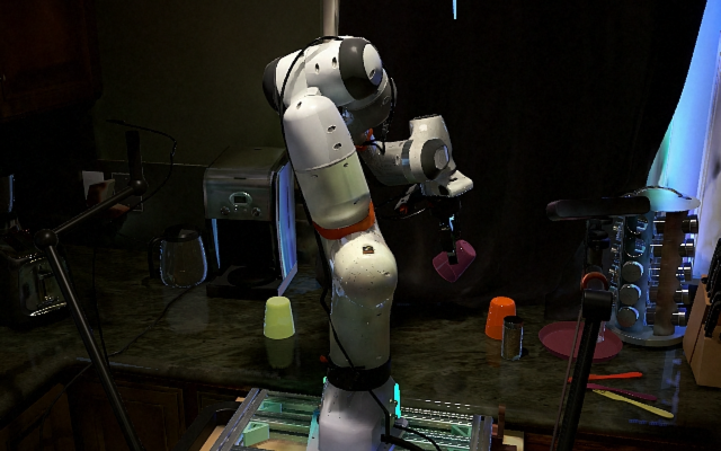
Q1. Quick one: depth of the glass carafe seen at x=176, y=249 in m?
A1. Depth: 1.99 meters.

Q2. Please identify which of point x=322, y=423 and the small shaker seen at x=507, y=347 is nearest the camera.
A2. point x=322, y=423

Q3. What's the depth of the plastic cup seen at x=445, y=270 in this frame in m?
A3. 1.73 meters, roughly.

Q4. Range to the coffee maker seen at x=256, y=249 in m?
A4. 2.08 meters, roughly.

